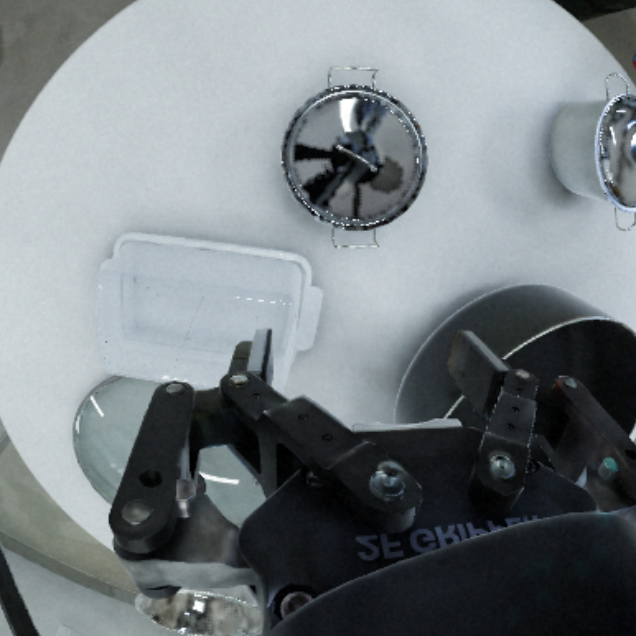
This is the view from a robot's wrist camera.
Operator: In the left-right direction, how far is the pot @ (x=580, y=124) from the fingers?
Robot: right by 0.195 meters
Operator: Must the jaws be moved left so they line up with the spot at pixel (x=455, y=23)?
Robot: no
Operator: In the direction the fingers point, how far is the pot @ (x=580, y=124) ahead of the jaws?
Robot: roughly 0.109 meters
Operator: Which way must you shift to be aligned with the spot at pixel (x=96, y=168): left or right?
Robot: left
Operator: how much further does the gripper need to advance to be level with the shiny silver cookware @ (x=325, y=170)
Robot: roughly 0.109 meters
Operator: Sighting down the gripper, is the shiny silver cookware @ (x=325, y=170) within 0.03 meters of that line?
Robot: no
